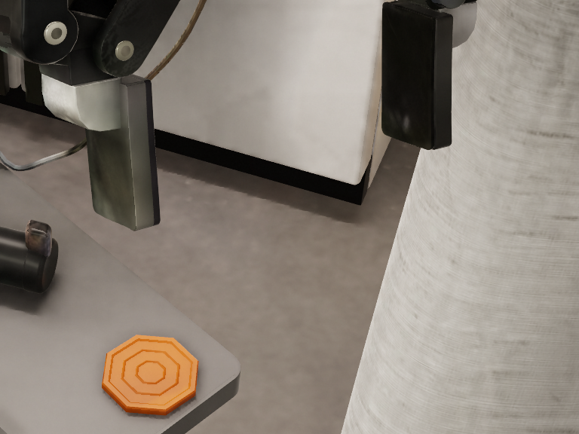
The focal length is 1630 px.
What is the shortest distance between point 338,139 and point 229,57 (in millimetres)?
189

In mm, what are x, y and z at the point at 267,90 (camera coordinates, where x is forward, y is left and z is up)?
(2242, 31, 175)

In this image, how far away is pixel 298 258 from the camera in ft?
7.661

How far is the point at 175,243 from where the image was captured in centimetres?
234.1

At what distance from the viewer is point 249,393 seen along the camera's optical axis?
216.1cm

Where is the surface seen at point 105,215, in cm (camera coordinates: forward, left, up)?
(39.4, 4.4, 0.0)

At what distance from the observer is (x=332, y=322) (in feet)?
7.403

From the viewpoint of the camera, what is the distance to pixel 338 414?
84.52 inches

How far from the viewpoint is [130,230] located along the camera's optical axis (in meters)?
2.353

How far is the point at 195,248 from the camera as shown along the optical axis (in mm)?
2337

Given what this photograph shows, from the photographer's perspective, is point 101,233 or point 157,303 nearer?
point 157,303

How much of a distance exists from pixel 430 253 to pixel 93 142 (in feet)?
0.745

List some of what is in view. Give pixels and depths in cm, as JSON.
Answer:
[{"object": "black cylinder", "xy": [29, 253], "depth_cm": 112.5}, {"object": "eight sided orange lid", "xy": [173, 377], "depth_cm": 110.4}]

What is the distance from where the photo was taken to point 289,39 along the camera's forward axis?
2166 mm

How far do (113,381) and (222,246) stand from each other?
1248 mm

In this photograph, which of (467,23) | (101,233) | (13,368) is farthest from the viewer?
(101,233)

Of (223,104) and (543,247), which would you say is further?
(223,104)

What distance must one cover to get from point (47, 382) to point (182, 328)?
104 mm
